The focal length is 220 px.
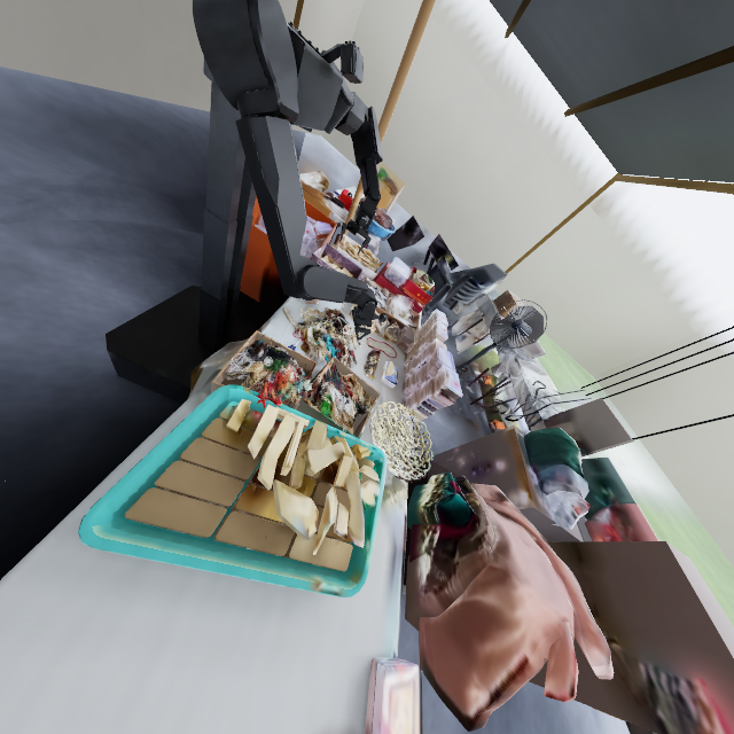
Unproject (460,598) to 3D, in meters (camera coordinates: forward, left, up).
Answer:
(0.653, -0.277, -0.686)

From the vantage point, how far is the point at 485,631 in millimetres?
605

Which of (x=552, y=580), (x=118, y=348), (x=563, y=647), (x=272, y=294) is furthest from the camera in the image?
(x=272, y=294)

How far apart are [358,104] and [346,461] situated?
118.9 centimetres

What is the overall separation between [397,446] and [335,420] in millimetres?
289

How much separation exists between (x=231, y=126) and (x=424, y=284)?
1.05 m

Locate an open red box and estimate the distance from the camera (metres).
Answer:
(429, 295), 1.310 metres

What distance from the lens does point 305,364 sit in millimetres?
769

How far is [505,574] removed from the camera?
0.61 meters

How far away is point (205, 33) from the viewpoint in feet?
1.07

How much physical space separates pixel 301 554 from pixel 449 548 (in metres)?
0.51

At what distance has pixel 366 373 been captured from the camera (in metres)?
0.94

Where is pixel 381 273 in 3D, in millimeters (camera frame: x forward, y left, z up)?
(1303, -85, 554)

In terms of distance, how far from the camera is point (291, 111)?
40.6cm

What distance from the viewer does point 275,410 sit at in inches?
21.39

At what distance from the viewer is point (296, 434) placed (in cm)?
53.3

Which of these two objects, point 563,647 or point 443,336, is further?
point 443,336

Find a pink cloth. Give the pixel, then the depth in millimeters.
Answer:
(514,600), 588 millimeters

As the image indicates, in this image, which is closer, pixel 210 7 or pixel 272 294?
pixel 210 7

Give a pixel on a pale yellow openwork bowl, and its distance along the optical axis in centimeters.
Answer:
(381, 431), 80.4 centimeters
